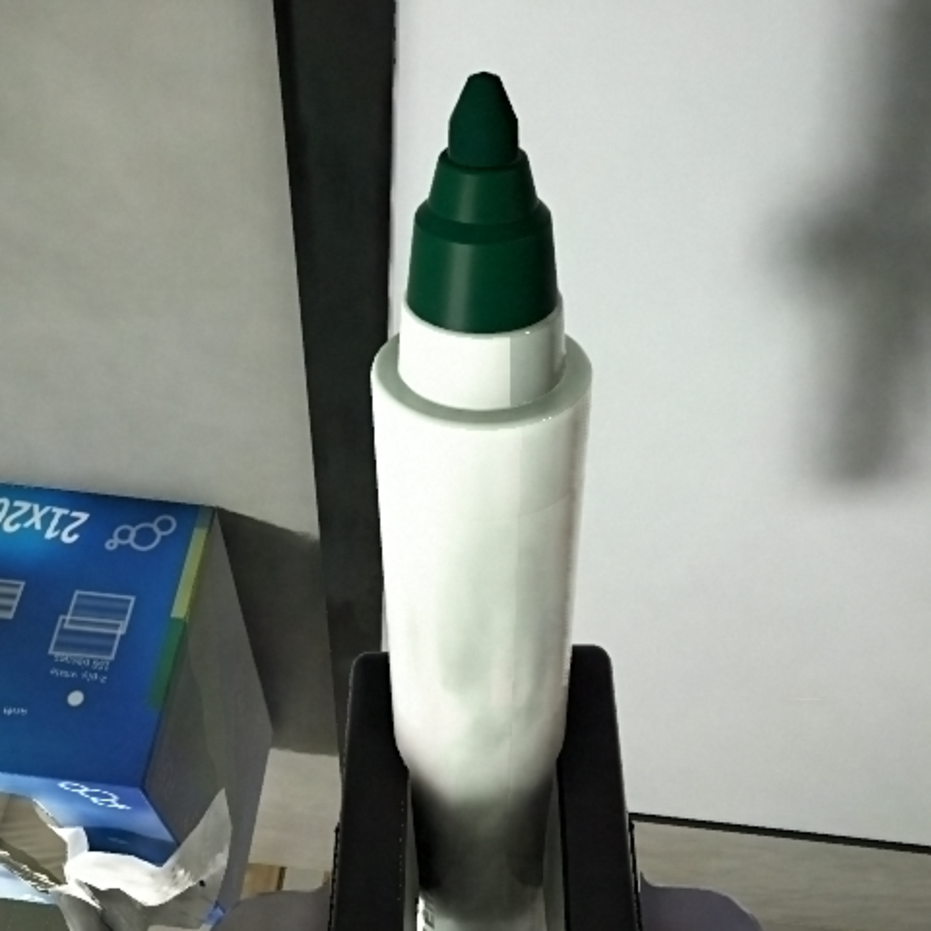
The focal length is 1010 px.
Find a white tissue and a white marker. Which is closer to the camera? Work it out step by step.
White tissue: at (105, 893), depth ≈ 39.7 cm
White marker: at (499, 677), depth ≈ 9.0 cm
Comparison: 9.0 < 39.7
Closer to the camera: white marker
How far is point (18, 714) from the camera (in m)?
0.291
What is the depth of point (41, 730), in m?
0.289
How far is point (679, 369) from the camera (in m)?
0.228
